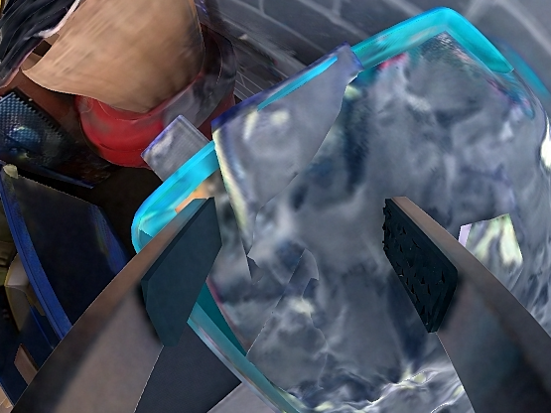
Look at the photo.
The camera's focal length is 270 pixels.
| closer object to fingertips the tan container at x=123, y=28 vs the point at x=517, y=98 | the point at x=517, y=98 |
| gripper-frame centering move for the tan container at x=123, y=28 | 18 cm left and 15 cm up |
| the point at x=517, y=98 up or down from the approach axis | up |
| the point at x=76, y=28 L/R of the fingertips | left |
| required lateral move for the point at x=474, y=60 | right |
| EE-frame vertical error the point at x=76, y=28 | 15 cm up |
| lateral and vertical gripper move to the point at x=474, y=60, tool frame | 10 cm right and 8 cm up |
